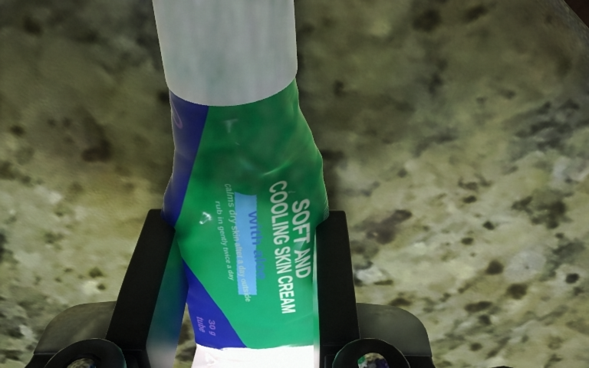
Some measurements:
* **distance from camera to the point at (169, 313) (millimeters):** 104
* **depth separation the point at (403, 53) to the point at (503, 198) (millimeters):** 21
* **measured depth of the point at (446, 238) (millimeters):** 138
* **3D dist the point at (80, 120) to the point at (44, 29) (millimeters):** 21
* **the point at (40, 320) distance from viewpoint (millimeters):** 157
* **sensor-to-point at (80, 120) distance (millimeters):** 118
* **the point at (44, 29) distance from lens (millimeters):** 107
